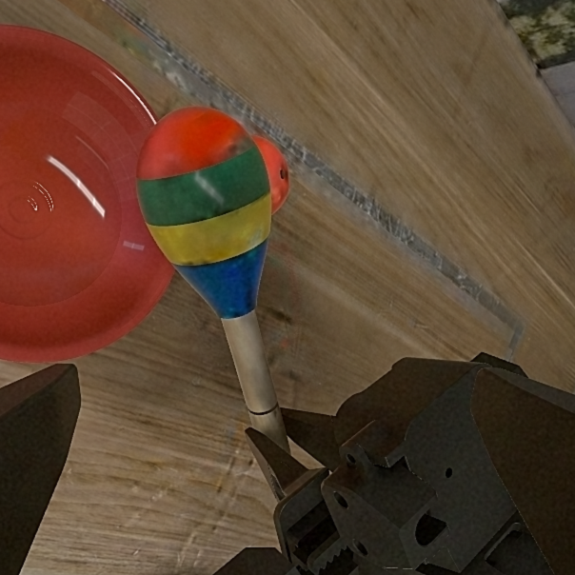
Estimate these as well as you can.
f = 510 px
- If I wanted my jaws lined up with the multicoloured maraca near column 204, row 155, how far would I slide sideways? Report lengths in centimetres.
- left 2 centimetres
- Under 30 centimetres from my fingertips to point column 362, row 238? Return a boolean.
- false
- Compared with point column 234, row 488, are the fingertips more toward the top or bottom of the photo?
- top
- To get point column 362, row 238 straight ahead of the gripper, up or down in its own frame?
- down
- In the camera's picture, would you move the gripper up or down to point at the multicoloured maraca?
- up
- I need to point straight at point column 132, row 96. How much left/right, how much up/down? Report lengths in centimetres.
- left 6 centimetres, then up 6 centimetres
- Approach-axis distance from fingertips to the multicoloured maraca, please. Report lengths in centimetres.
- 10 centimetres
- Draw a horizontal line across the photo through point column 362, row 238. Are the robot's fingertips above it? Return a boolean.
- false
